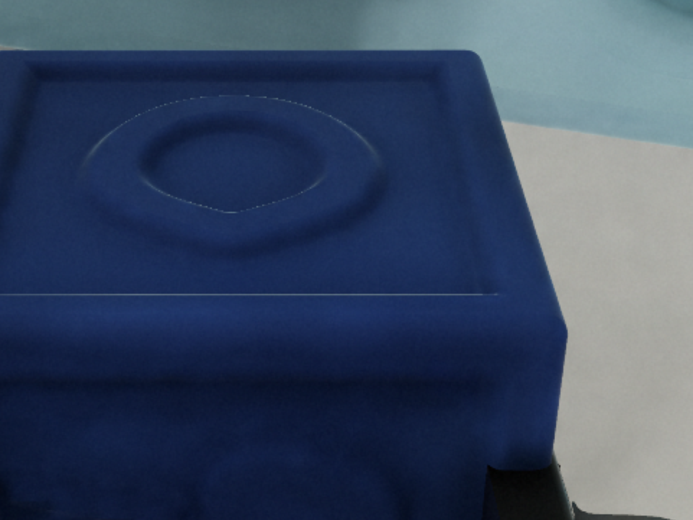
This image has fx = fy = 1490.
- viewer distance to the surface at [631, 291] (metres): 0.37
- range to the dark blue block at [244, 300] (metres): 0.12
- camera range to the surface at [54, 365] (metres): 0.12
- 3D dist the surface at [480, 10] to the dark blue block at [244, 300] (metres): 0.11
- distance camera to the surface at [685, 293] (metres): 0.37
